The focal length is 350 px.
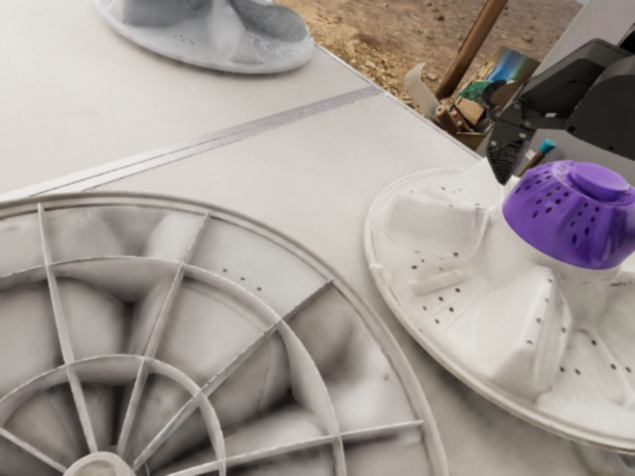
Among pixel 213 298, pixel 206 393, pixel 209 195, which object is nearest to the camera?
pixel 206 393

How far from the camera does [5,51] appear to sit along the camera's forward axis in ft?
1.181

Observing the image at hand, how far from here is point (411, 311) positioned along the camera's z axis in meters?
0.265

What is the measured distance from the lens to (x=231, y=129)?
380mm

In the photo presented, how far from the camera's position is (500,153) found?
265 mm

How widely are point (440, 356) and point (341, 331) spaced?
77mm

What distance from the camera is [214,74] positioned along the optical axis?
0.444 meters

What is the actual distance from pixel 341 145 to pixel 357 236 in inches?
5.63

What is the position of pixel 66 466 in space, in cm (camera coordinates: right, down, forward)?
(-11.1, 10.2, 15.6)

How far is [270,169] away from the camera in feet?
1.174

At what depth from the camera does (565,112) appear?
0.212 meters

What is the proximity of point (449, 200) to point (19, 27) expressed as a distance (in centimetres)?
51.2

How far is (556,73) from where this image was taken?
0.195 metres

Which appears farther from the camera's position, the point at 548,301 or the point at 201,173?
the point at 201,173

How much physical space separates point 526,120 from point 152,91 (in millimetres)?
363

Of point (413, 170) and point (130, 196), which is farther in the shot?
point (413, 170)

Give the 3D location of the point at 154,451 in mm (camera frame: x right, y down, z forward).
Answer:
(-78, 102, 168)
